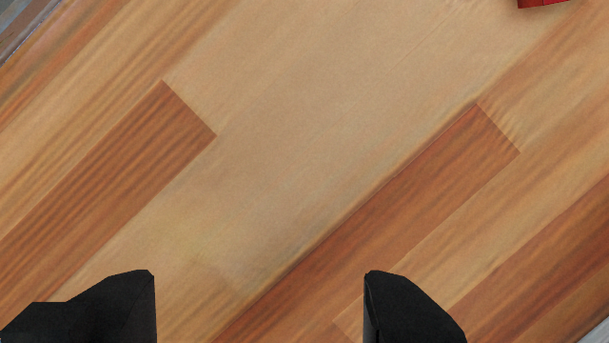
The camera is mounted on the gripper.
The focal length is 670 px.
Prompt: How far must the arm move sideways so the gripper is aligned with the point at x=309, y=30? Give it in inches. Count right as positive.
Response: 0.5

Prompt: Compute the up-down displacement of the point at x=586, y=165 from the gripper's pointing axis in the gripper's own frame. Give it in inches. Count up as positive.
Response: 0.7

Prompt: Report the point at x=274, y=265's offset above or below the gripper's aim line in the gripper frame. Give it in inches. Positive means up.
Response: -1.0

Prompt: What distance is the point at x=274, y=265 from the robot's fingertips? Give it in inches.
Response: 4.2

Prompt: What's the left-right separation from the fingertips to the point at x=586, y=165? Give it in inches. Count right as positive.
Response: 5.0

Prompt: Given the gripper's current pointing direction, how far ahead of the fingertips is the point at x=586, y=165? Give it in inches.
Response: 4.1

